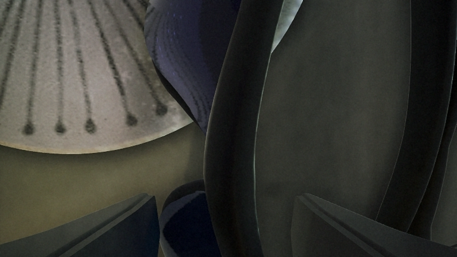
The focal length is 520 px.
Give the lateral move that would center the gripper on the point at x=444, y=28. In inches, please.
right 1.5 inches
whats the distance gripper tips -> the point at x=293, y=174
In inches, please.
0.9 inches
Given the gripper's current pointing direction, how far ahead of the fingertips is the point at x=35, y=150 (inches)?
0.5 inches
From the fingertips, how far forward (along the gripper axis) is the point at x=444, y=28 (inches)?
0.6 inches
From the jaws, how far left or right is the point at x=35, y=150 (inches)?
left 1.5 inches
